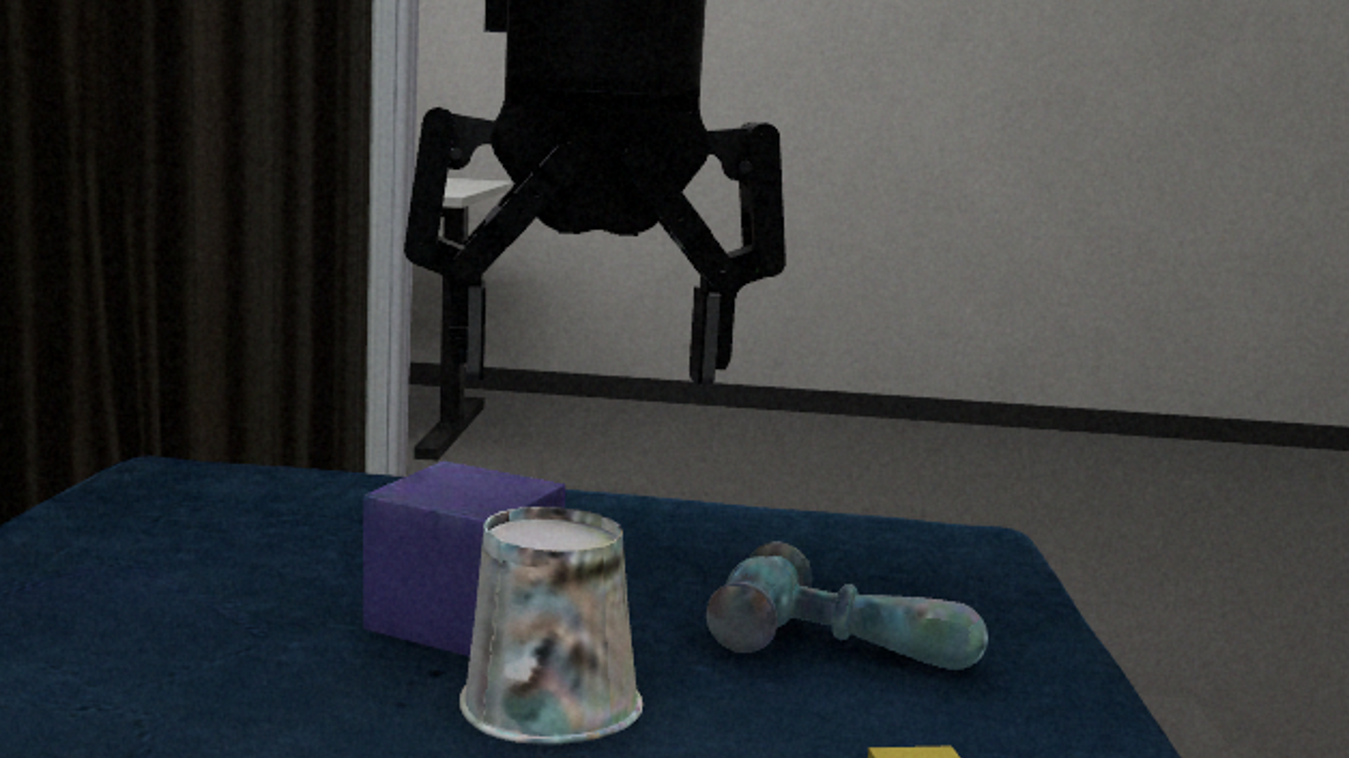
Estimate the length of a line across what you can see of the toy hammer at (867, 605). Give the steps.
Actual size ≈ 12.4 cm
Edges: (713, 593), (979, 614)
Size in the image = √((979 - 713)² + (614 - 593)²) = 267 px
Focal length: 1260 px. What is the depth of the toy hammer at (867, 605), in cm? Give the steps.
Distance = focal length · actual size / size in the image = 1260 · 12.4 / 267 = 58.5 cm
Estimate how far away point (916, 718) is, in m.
0.549
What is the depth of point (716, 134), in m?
0.490
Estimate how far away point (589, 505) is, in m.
0.818
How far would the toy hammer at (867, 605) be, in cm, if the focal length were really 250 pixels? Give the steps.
Distance = focal length · actual size / size in the image = 250 · 12.4 / 267 = 11.6 cm
